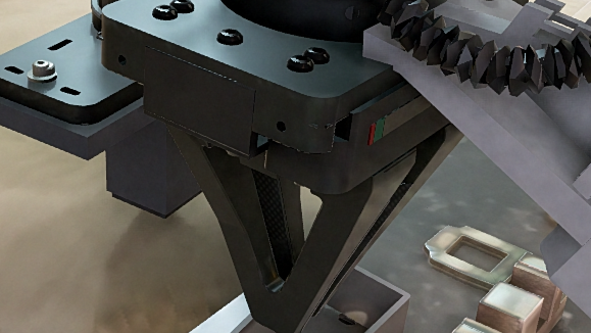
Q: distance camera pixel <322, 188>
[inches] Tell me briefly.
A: Roughly 9.5 inches.
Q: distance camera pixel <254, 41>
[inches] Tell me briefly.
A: Roughly 9.7 inches.
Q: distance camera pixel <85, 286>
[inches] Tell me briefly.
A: Roughly 23.5 inches.
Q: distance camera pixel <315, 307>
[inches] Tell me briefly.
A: Roughly 12.2 inches.
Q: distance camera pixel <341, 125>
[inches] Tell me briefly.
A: Roughly 9.3 inches.
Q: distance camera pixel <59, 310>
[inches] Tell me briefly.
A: Roughly 23.1 inches.
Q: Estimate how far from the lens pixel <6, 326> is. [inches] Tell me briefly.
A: Around 22.8 inches.
